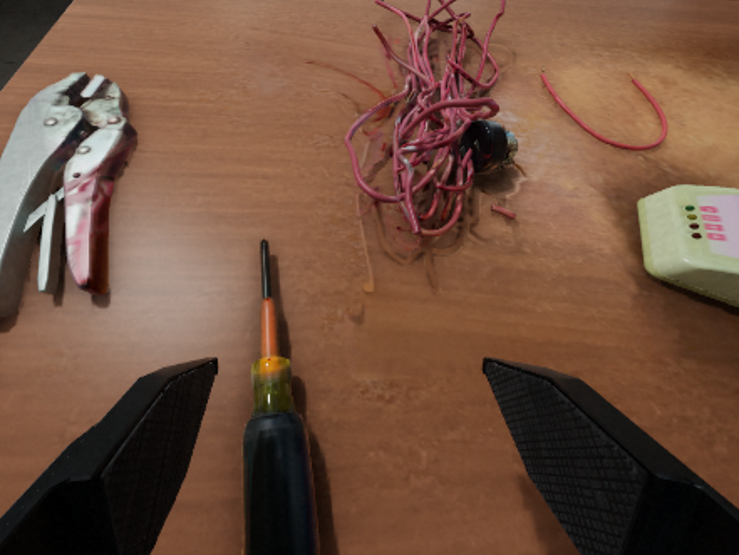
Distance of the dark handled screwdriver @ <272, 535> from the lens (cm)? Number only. 10.5
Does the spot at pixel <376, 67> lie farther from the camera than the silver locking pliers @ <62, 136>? yep
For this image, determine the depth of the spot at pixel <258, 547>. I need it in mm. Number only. 104
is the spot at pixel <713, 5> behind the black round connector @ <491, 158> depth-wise yep
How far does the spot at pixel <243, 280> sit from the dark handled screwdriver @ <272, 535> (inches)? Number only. 4.3
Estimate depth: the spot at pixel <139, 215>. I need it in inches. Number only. 6.9
